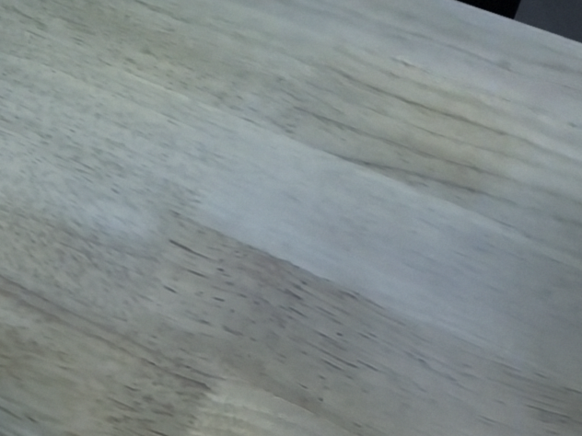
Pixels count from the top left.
Is the distance from the camera to pixel <577, 25> smaller than the distance from the camera to pixel <460, 304>? -> No.
Tell me the distance from the viewpoint to pixel <151, 402>. -> 28.4 centimetres.
Compute the depth of pixel <565, 139> in camera coordinates. -> 29.8 centimetres.
How far is it from pixel <577, 25> over to pixel <460, 304>? -> 88.9 centimetres.
How far does pixel <414, 73> sit from pixel <565, 139>? -> 6.8 centimetres.
More than 23 centimetres between the camera and pixel <344, 307>? -> Yes.
Depth of pixel <414, 73> from the viewer? -> 31.3 centimetres.
depth from camera for pixel <541, 346> -> 27.7 centimetres.
